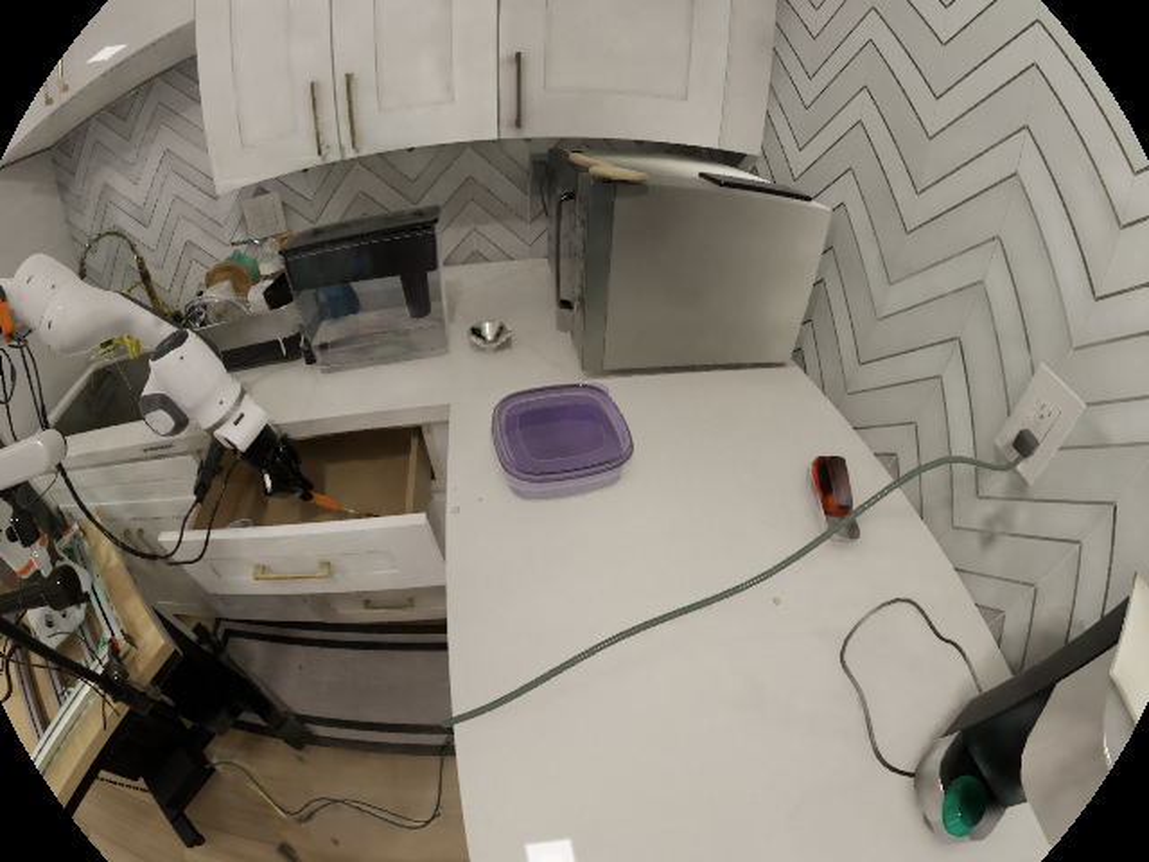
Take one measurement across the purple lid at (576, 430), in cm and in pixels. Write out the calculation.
Physical span ≈ 16.4 cm
Endpoints: (493, 442), (626, 423)
Span in the image = √((626 − 493)² + (442 − 423)²) = 134 px
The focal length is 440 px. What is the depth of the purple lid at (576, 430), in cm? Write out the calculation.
Distance from the camera = focal length × physical span ÷ span in the image = 440 × 16.4 ÷ 134 = 53.9 cm
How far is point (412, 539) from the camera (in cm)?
59.6
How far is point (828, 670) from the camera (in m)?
0.363
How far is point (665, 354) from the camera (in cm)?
71.1
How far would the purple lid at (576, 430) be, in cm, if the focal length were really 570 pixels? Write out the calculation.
Distance from the camera = focal length × physical span ÷ span in the image = 570 × 16.4 ÷ 134 = 69.8 cm
